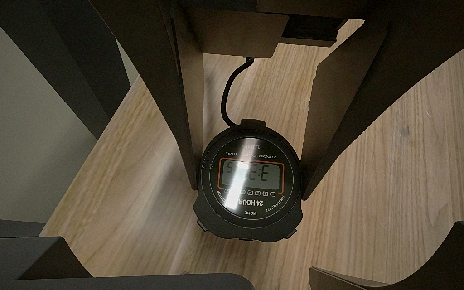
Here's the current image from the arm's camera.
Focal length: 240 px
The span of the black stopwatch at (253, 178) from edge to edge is 57 mm.
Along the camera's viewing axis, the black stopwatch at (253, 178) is 131 mm out.
